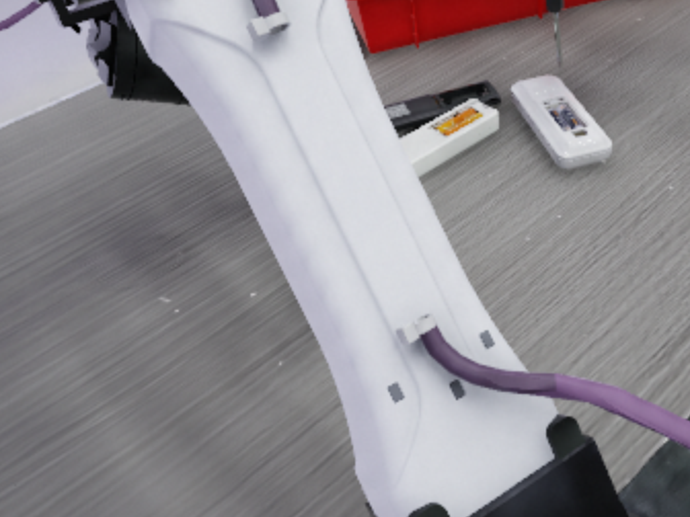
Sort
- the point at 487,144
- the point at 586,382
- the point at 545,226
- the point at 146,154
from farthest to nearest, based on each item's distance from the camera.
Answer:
the point at 146,154 > the point at 487,144 > the point at 545,226 > the point at 586,382

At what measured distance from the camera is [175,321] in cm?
56.3

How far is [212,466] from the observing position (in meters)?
0.47

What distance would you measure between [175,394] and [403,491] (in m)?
0.31

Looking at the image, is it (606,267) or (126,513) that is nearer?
(126,513)

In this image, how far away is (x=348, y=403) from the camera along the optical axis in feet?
0.85

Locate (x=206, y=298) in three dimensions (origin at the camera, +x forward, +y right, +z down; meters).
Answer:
(0.575, -0.101, 0.029)

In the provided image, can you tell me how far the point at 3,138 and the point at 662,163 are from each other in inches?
25.51

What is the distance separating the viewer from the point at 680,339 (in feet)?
1.52

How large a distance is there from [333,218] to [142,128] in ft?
1.95

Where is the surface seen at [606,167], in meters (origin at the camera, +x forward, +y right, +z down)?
(0.602, 0.220, -0.076)

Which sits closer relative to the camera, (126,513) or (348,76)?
(348,76)

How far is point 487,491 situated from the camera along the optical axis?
0.23 meters

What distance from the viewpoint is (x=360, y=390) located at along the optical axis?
237 millimetres

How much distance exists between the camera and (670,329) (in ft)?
1.54

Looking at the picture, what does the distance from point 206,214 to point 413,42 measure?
31.9cm

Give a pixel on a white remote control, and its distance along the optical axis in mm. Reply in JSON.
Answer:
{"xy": [424, 150], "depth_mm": 627}

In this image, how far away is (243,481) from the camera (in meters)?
0.46
